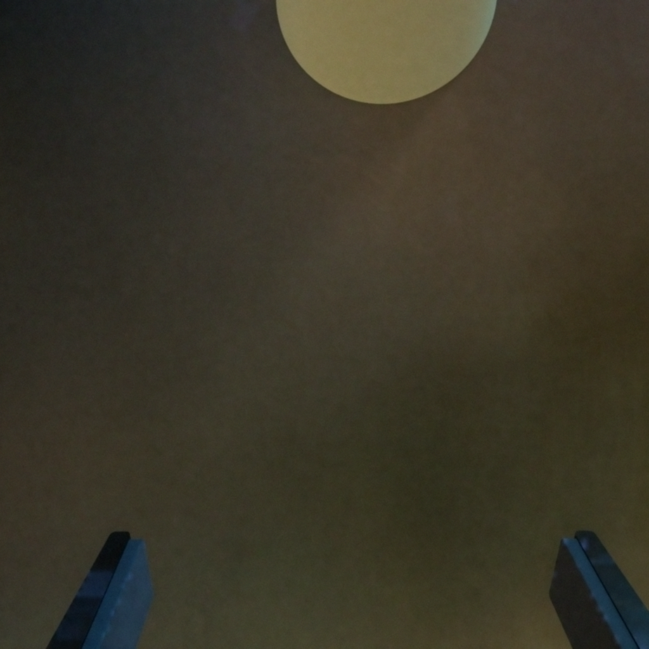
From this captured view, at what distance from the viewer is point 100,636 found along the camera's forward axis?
3.77 inches

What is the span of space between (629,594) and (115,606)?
0.097 m

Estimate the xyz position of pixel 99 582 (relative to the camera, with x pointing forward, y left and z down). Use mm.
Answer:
(106, 44, 50)

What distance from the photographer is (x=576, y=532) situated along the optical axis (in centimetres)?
11.7

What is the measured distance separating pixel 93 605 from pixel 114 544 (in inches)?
0.58

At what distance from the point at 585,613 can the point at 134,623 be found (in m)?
0.090

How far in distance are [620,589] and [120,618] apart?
0.314ft

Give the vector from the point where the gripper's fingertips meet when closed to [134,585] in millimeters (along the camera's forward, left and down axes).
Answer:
(-10, 45, 0)

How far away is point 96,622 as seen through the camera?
0.322 ft

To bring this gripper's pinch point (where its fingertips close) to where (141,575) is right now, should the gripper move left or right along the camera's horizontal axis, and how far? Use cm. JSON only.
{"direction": "left", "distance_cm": 4.5}

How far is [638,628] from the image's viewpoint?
97mm

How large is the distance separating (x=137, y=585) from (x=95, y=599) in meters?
0.012

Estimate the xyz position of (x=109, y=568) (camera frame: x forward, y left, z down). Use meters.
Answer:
(0.109, 0.043, 0.049)

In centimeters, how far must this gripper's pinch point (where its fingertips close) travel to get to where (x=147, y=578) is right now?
4.5

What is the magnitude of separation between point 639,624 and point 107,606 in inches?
3.82

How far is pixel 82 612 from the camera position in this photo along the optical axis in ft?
0.326

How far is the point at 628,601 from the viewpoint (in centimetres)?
10.2

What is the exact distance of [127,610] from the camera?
10.7cm

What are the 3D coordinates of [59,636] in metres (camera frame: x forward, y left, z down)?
(0.095, 0.046, 0.055)

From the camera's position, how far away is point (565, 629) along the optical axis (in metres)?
0.115

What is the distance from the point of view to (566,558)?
0.376 feet
